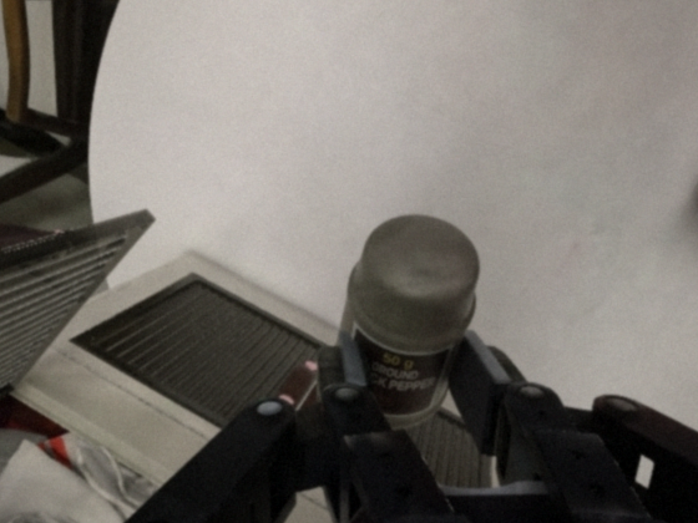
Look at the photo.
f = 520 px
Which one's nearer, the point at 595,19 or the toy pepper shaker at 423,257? the toy pepper shaker at 423,257
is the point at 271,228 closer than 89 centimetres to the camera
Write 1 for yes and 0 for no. 1
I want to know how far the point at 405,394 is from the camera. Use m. 0.160 metres
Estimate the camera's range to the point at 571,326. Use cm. 57.2 centimetres
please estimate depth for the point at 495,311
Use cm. 58.8 centimetres
